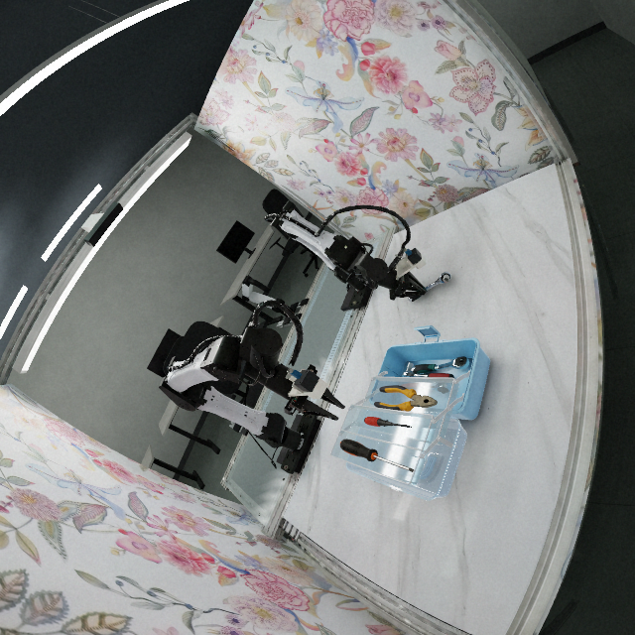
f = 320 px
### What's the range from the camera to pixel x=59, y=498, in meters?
0.38 meters.

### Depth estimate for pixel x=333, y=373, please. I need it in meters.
1.06 meters.

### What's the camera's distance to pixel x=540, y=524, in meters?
0.33 meters.

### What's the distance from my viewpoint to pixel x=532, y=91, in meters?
0.54 meters.

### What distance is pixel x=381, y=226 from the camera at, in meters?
1.32 meters.

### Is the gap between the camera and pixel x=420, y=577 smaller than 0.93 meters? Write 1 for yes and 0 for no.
1

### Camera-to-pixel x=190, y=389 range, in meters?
0.76 meters.

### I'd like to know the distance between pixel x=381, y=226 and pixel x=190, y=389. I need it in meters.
1.00 meters.

